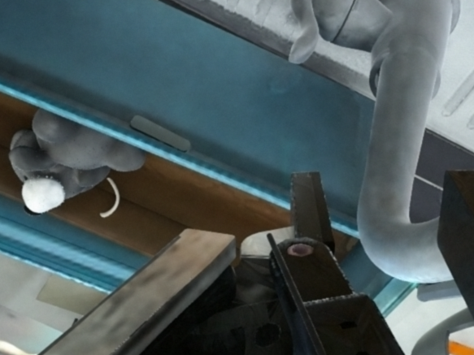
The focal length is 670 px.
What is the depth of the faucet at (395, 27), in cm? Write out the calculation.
Real span ≈ 5.3 cm
Edge pixels: (347, 14), (447, 42)
Span in the image = √((447 − 347)² + (42 − 14)²) = 104 px
Distance from the camera = focal length × real span ÷ span in the image = 670 × 5.3 ÷ 104 = 34.1 cm
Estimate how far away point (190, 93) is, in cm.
30.0
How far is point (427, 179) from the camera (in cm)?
39.8
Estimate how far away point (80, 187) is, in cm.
31.4
